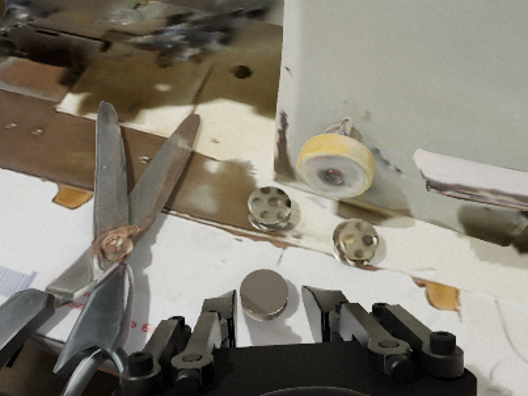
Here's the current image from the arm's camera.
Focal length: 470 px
1. I need the distance between the fingertips and the spot at 37,68. Give it in centimetres.
Around 23.6 centimetres
2. which direction should the robot hand go, and how much, to face the spot at 455,205 straight on
Give it in centimetres.
Right: 9.7 centimetres, up: 4.3 centimetres
